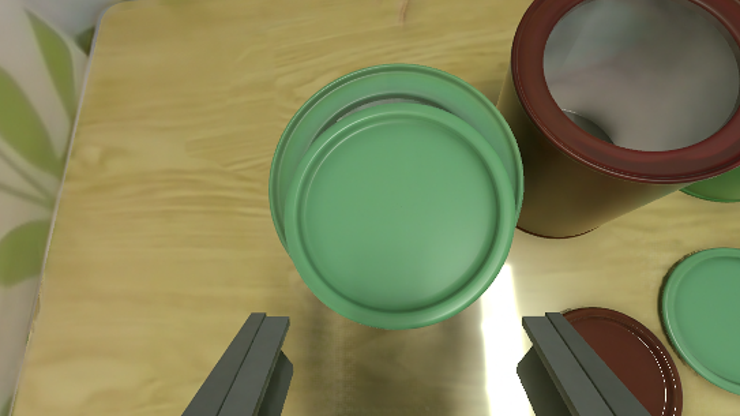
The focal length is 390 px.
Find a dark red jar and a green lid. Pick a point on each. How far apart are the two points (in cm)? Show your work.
Dark red jar: pixel (603, 56), depth ≈ 23.1 cm
Green lid: pixel (443, 229), depth ≈ 14.5 cm
Gap across the image ≈ 14.3 cm
Depth gap = 23.1 − 14.5 = 8.6 cm
Total distance = √(gap across the image² + depth gap²) = √(14.3² + 8.6²) = 16.7 cm
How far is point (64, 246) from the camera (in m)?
0.327
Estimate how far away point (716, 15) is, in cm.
16.0
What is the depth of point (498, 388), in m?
0.253
